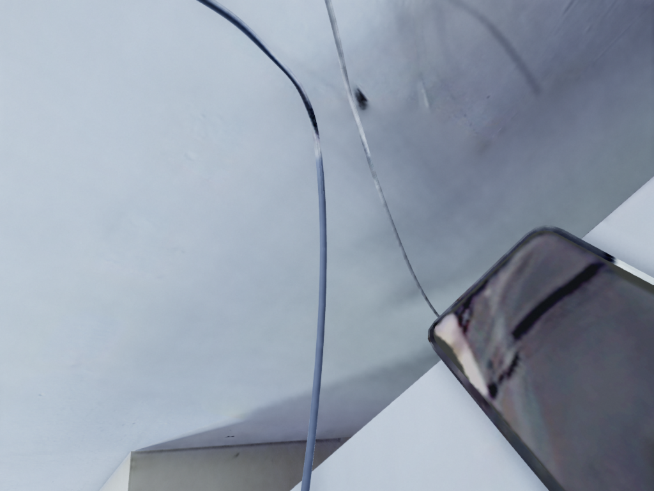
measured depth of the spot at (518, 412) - 119 millimeters
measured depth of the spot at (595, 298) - 114 millimeters
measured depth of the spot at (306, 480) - 166 millimeters
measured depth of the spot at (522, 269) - 134 millimeters
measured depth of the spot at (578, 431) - 106 millimeters
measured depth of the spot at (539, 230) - 134 millimeters
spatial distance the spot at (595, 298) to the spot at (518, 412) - 51 millimeters
